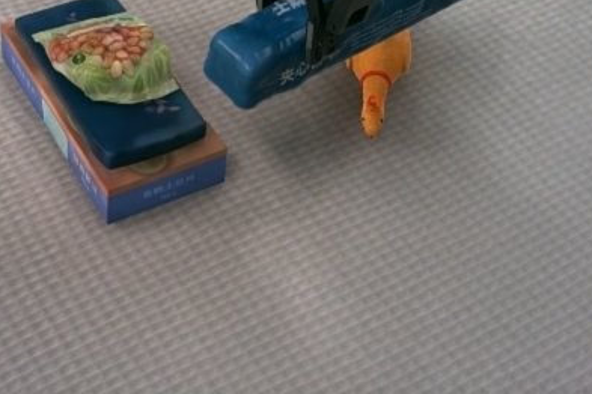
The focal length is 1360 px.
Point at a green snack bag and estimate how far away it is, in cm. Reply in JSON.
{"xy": [109, 63], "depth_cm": 97.6}
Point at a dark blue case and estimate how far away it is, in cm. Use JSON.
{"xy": [140, 133], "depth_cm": 95.5}
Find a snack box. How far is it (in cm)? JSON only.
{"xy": [211, 152], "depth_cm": 96.8}
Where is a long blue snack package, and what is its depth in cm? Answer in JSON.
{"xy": [247, 80], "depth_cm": 87.6}
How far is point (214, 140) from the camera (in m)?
0.98
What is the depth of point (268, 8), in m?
0.91
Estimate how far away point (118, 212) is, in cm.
95.9
